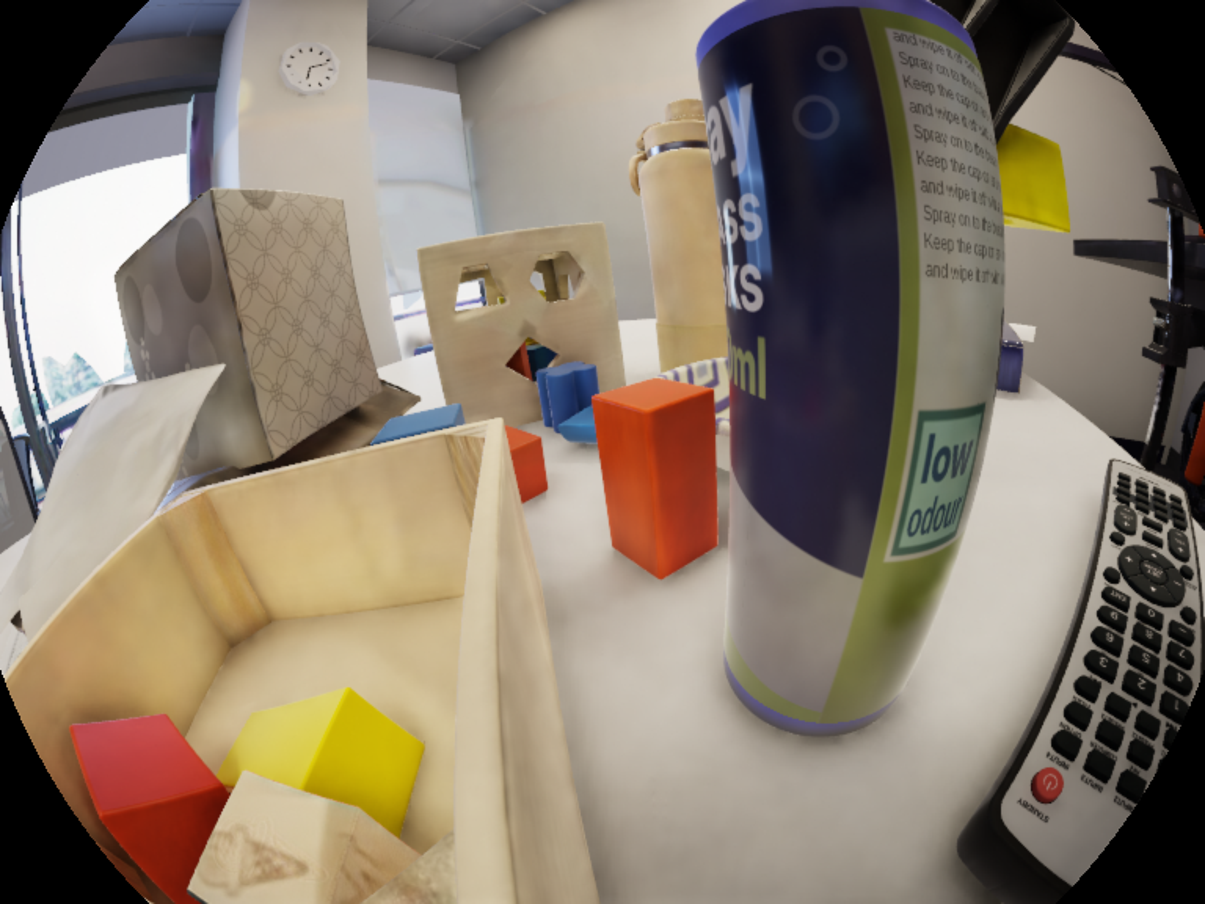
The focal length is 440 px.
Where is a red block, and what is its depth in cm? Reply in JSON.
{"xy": [658, 506], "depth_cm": 13.4}
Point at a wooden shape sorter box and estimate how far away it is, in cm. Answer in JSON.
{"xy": [460, 344], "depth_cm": 29.0}
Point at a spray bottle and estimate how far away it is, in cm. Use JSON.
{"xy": [824, 162], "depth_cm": 4.0}
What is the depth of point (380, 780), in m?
0.068
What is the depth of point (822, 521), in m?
0.058
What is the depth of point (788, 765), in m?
0.075
